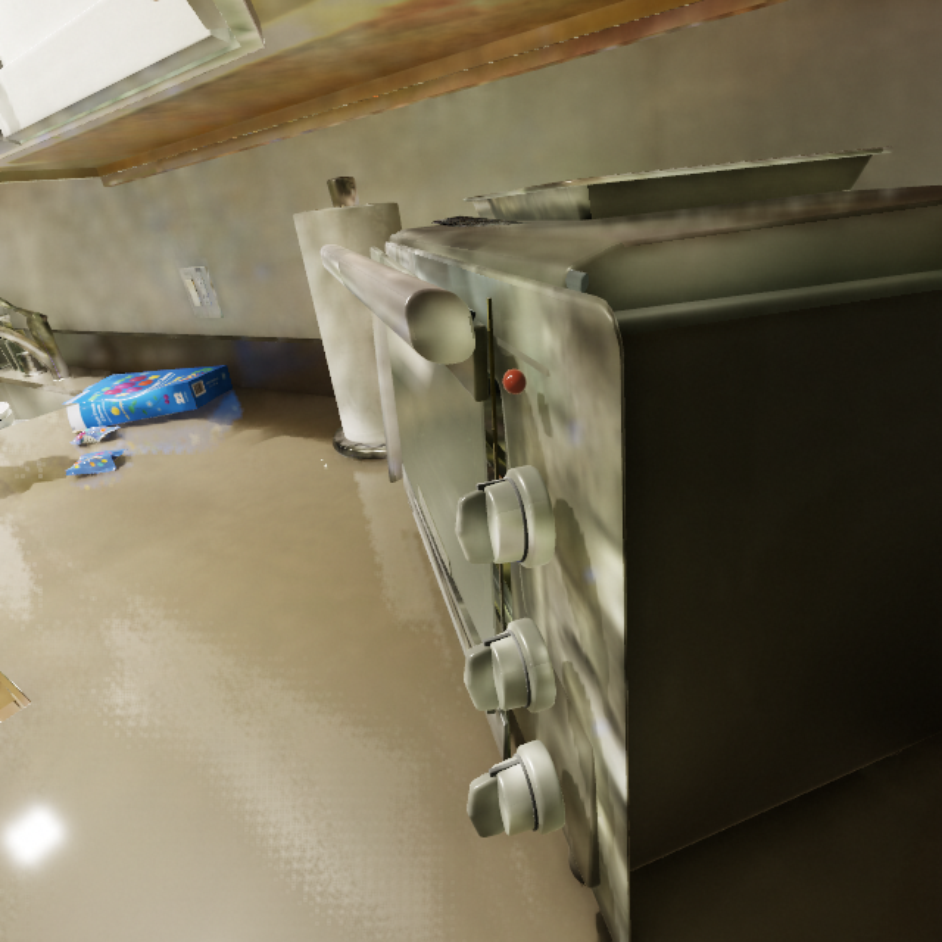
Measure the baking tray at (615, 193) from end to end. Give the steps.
Real size ≈ 26.6 cm
Edges: (476, 211), (863, 168)
Size in pixels = √((863 − 476)² + (211 − 168)²) = 389 px
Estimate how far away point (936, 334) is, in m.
0.18
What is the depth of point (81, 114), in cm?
58.9
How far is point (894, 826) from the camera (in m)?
0.27
